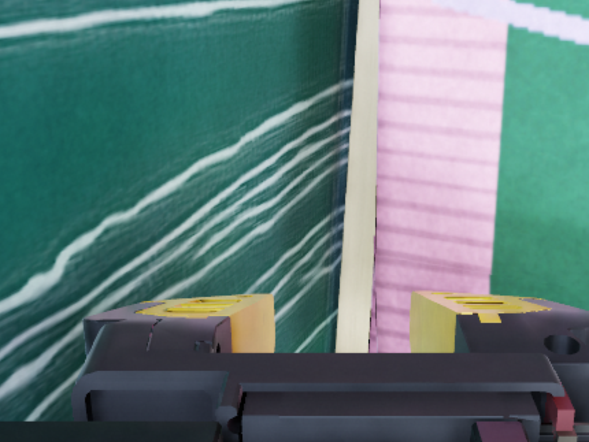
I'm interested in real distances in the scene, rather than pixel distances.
How far would I have to move to get from pixel column 11, row 143 to pixel column 499, row 341 in a straight line?
Answer:
9.9cm
the depth at pixel column 499, row 341?
Answer:
13.1cm
nearer the camera? pixel column 455, row 341 or pixel column 229, row 21
Answer:
pixel column 455, row 341
Tell me how far into the scene pixel column 11, row 143 sits, measured from the camera.
Answer:
15.9cm
From this vantage point, how far off is pixel column 144, row 383?
Answer:
11.8cm
